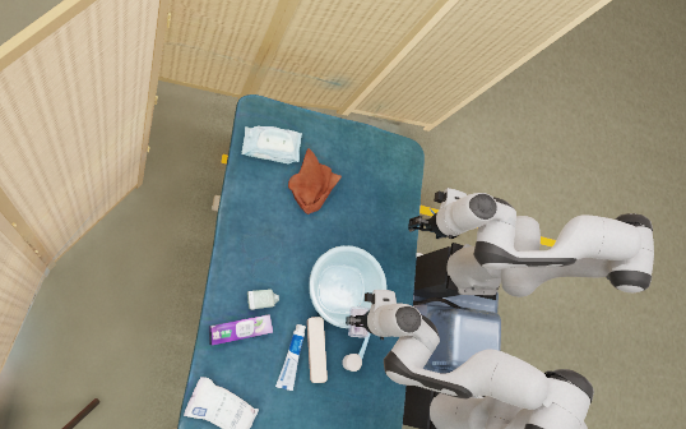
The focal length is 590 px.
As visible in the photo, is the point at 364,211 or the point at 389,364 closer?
the point at 389,364

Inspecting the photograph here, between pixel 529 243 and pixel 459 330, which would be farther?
pixel 459 330

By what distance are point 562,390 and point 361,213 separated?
0.912m

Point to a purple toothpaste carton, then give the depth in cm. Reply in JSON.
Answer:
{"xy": [228, 333], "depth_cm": 177.2}

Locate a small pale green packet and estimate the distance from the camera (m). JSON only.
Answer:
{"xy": [254, 303], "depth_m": 1.832}

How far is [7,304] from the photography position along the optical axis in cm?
185.7

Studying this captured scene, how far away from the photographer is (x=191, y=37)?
2.274m

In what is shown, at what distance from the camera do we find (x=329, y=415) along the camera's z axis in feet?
6.113

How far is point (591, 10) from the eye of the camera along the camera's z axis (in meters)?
2.042

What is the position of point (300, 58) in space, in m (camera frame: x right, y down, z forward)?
(-0.175, -0.638, 2.397)

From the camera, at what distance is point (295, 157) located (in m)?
1.964

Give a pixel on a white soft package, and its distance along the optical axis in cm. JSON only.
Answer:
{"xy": [222, 415], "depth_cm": 171.9}

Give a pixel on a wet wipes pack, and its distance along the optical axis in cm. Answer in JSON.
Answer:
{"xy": [277, 138], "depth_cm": 193.1}

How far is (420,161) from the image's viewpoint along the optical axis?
2.182 meters

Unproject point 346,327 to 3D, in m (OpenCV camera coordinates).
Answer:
(0.010, 0.356, 1.854)

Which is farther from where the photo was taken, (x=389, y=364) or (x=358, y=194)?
(x=358, y=194)

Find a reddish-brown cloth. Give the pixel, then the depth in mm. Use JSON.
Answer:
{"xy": [302, 187], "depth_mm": 1974}

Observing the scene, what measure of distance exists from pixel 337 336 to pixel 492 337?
1.897 feet

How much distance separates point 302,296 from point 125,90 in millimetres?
842

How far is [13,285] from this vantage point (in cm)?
183.7

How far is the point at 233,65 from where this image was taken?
2.468 m

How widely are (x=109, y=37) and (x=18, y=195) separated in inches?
20.26
